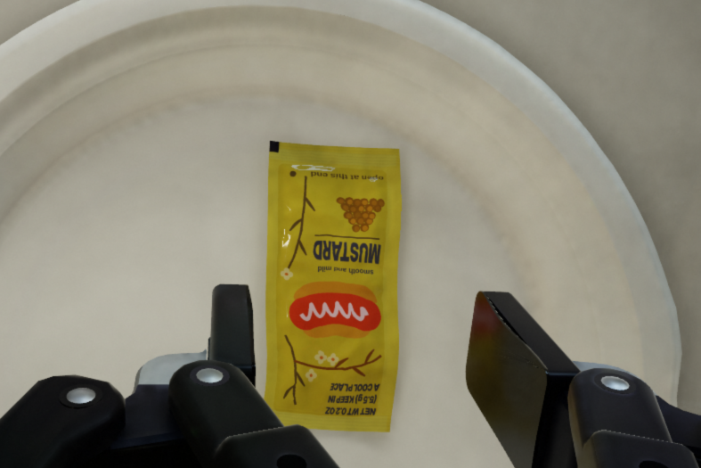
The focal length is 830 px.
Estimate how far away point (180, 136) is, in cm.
23.9
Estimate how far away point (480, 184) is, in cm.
24.1
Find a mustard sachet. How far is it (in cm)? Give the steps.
Position in the image: (333, 201)
Opposite edges: (330, 430), (335, 146)
Size in the image = sqrt((335 - 330)^2 + (430 - 146)^2) = 284 px
Real size ≈ 8.0 cm
Depth = focal length * real size / size in the image = 830 * 8.0 / 284 = 23.4 cm
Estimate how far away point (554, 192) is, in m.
0.23
